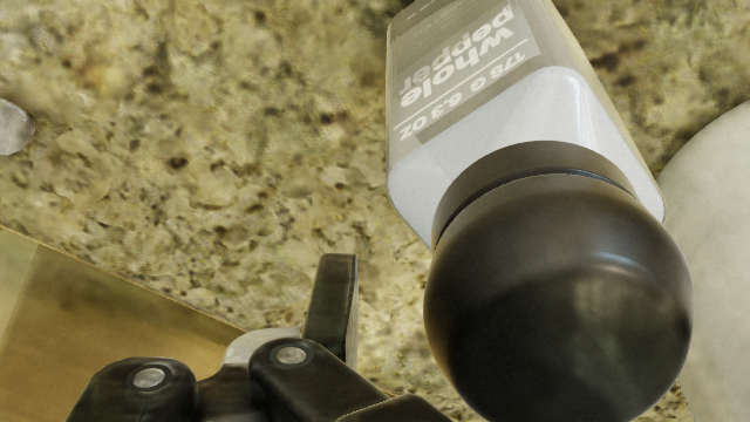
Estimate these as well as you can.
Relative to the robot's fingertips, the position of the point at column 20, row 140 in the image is higher.
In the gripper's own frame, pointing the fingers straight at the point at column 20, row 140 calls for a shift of 177 mm left and 12 mm down.
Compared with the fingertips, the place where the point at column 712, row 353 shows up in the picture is lower.
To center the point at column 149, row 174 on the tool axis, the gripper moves 132 mm left and 29 mm down.
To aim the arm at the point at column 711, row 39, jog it 80 mm right and 27 mm up.
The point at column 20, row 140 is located 229 mm from the end effector's fingertips.
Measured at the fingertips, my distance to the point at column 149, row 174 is 207 mm.
